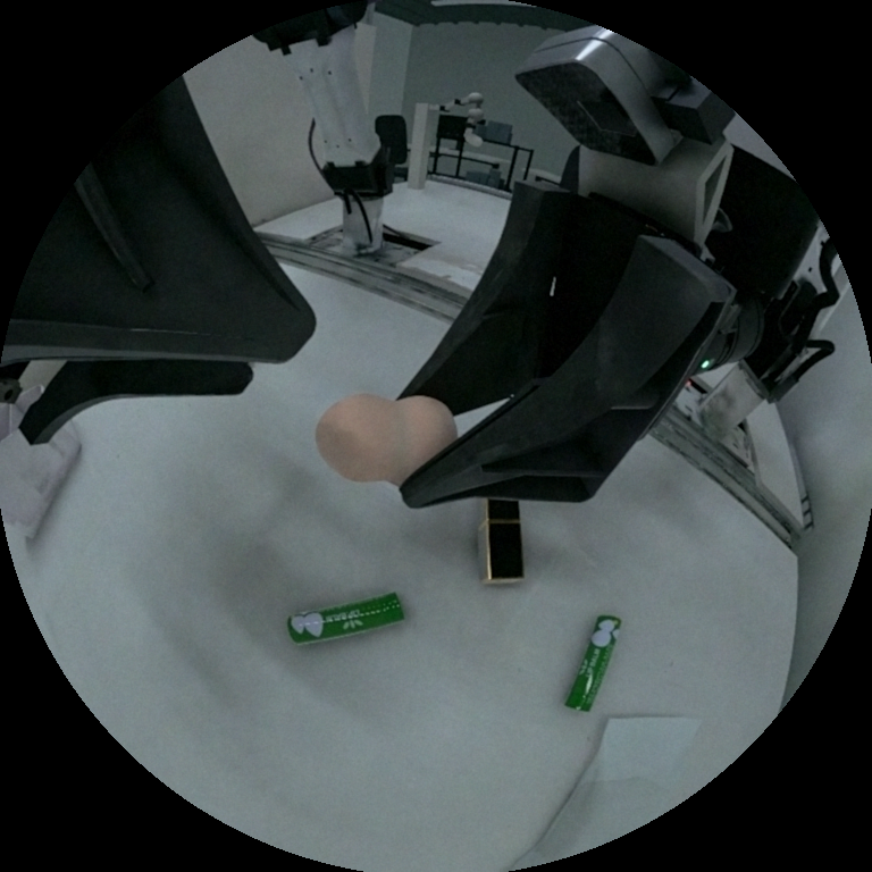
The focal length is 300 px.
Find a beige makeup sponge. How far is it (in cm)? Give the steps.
Pixel: (384, 446)
Edge pixels: (384, 480), (388, 399)
Size in pixels = sqrt((388 - 384)**2 + (480 - 399)**2) = 81 px
True size ~ 3.0 cm
Distance from the camera = focal length * true size / size in pixels = 300 * 3.0 / 81 = 11.1 cm
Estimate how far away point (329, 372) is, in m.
0.26
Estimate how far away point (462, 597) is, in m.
0.17
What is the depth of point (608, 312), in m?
0.06
